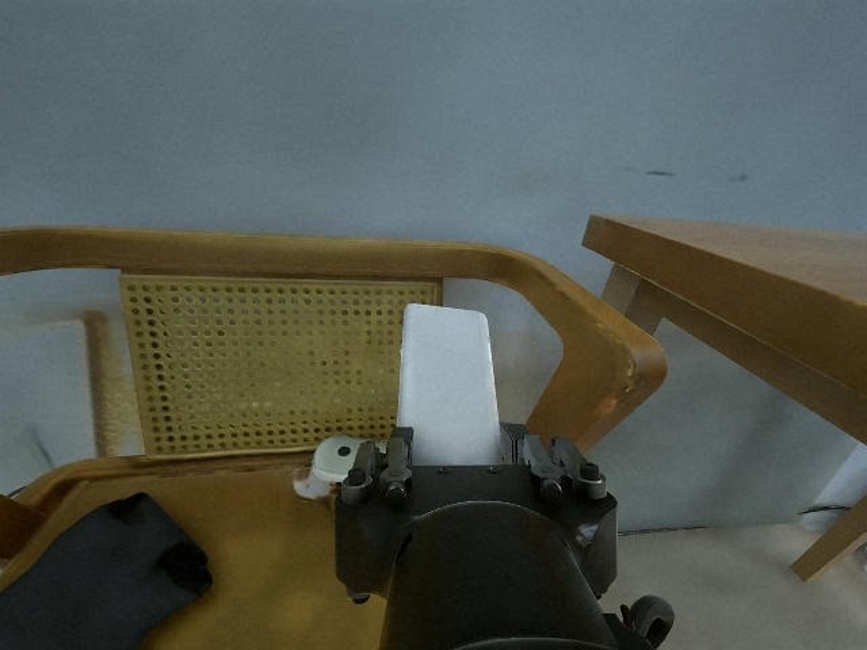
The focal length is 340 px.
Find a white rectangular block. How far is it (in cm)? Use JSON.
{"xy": [458, 427], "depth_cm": 19.5}
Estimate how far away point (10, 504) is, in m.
0.315
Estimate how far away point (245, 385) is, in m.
0.392
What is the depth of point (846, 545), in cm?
69.5
